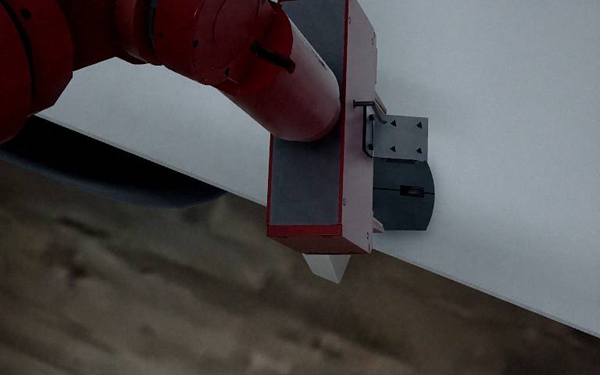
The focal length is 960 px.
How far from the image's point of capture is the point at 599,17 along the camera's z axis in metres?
0.77

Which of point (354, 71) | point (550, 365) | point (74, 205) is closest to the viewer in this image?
point (354, 71)

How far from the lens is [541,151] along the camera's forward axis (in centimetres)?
74.7

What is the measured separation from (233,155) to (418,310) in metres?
0.79

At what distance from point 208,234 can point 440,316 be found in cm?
38.8

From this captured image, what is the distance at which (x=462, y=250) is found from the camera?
2.416 feet

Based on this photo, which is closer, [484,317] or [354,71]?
[354,71]

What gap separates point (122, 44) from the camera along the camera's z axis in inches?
15.61

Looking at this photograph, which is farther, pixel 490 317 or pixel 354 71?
pixel 490 317

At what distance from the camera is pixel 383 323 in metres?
1.49

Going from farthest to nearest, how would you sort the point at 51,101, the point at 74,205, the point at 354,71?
the point at 74,205
the point at 354,71
the point at 51,101

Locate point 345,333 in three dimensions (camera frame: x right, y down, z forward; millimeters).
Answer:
(71, 226, 1488)

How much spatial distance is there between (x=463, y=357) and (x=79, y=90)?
87.2 cm

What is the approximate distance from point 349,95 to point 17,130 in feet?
0.79

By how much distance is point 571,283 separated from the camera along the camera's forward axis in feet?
2.38

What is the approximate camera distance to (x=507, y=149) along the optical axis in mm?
750

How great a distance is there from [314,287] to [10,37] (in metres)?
1.22

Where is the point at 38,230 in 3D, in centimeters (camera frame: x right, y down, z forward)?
(-42.6, 7.1, 156.2)

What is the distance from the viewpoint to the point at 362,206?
1.828 feet

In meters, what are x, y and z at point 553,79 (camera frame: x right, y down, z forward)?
(0.200, -0.086, 0.759)

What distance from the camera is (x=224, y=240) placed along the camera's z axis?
1.53 meters

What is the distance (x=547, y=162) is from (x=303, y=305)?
2.643ft

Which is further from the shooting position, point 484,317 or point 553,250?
point 484,317
